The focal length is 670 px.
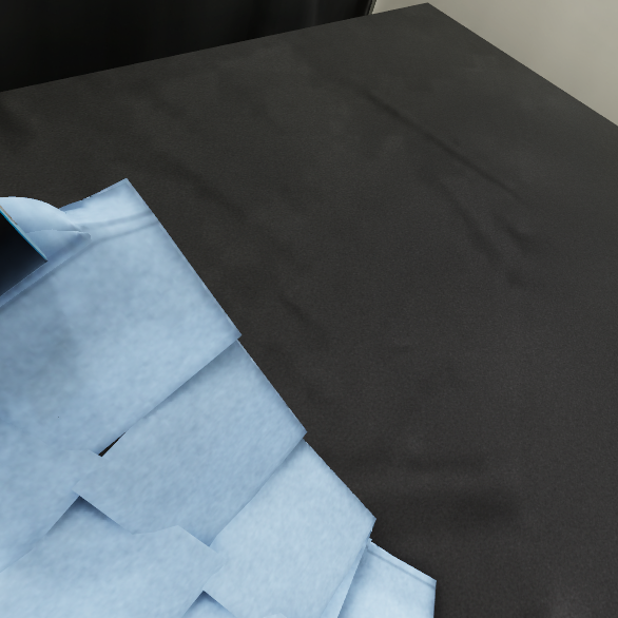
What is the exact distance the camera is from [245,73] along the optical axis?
70.9 centimetres

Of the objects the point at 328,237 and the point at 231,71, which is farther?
the point at 231,71

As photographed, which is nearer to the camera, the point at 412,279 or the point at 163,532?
the point at 163,532

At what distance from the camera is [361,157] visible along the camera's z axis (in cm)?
66.2

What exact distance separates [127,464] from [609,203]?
0.65 m

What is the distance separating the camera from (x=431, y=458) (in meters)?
0.45

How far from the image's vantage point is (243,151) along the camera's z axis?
619 millimetres

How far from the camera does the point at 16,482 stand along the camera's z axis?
24.1 cm

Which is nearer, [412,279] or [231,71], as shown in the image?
[412,279]

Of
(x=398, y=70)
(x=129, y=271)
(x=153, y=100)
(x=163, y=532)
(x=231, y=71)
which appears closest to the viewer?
(x=129, y=271)

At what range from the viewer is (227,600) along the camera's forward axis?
303mm

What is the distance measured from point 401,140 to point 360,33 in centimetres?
23.0

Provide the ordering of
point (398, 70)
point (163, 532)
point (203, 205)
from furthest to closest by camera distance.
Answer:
1. point (398, 70)
2. point (203, 205)
3. point (163, 532)

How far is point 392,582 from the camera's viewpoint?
1.247 ft

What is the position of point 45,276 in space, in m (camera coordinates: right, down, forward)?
(-0.079, -0.010, 0.211)

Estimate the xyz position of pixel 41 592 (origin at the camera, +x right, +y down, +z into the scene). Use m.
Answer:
(-0.096, 0.103, 0.259)

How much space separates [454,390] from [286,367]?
0.13 m

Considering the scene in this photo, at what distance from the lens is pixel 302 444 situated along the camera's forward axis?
0.33 metres

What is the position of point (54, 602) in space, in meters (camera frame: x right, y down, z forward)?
(-0.093, 0.108, 0.262)

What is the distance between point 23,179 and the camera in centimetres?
52.7

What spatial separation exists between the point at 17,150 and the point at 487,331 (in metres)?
0.40

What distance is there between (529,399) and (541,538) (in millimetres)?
113

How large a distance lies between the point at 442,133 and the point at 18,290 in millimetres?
610
